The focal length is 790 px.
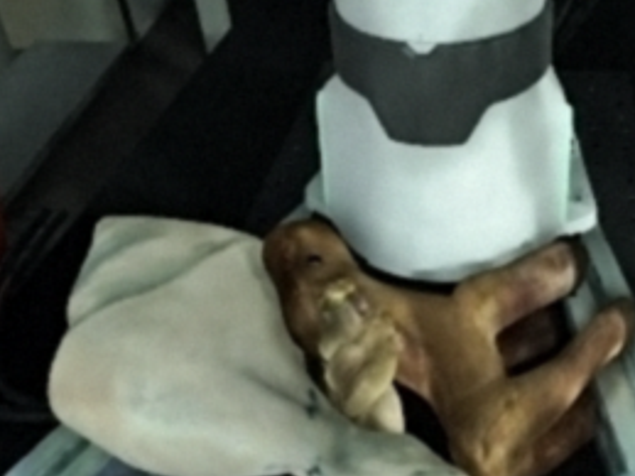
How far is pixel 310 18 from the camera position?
93.4 centimetres

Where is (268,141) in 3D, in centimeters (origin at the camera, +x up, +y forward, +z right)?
(8.5, 72.4, -3.9)

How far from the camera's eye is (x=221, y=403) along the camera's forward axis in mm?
356

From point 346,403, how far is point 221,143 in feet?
1.313

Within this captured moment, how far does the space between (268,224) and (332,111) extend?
16.4 cm

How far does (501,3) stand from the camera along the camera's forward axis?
368 millimetres

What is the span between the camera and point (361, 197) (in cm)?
46.0

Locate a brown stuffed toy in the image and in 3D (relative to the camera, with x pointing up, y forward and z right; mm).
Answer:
(467, 334), at (-51, 406, 78)

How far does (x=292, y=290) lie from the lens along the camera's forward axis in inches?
16.27

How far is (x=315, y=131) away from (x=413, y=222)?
0.928ft

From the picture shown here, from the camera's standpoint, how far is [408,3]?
368 millimetres

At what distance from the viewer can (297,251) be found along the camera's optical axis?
16.79 inches

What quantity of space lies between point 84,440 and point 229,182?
0.977 ft

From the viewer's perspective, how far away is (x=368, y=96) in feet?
1.342

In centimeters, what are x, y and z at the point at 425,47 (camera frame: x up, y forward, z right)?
(9.1, 37.9, 5.3)
